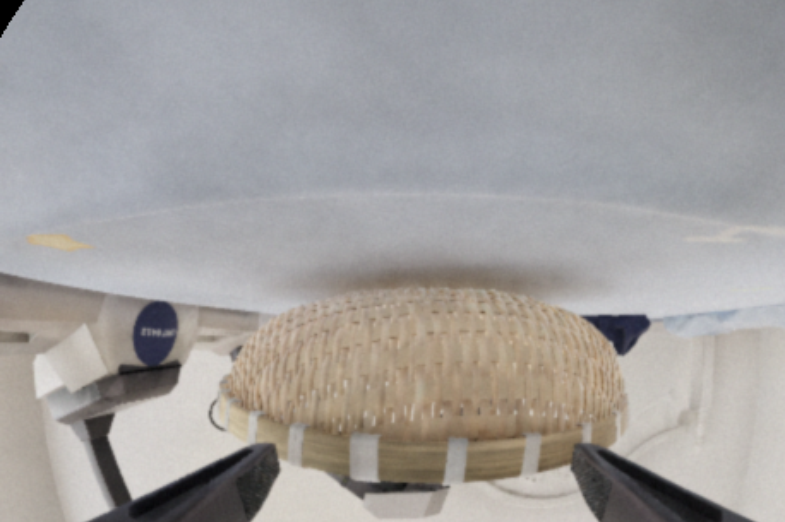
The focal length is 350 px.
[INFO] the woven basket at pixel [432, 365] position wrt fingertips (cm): right by 0.2, then up by 2.5, then forward by 2.6
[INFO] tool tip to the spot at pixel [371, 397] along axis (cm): 2.1
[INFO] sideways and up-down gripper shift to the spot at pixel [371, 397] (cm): left by 1.8, then up by 1.4
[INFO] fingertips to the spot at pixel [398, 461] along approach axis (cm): 0.9
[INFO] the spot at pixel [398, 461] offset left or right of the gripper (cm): left by 0.8
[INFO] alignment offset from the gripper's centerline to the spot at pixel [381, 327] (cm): left by 1.7, then up by 3.5
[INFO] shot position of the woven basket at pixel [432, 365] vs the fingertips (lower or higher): higher
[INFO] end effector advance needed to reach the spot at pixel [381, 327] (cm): 4.1
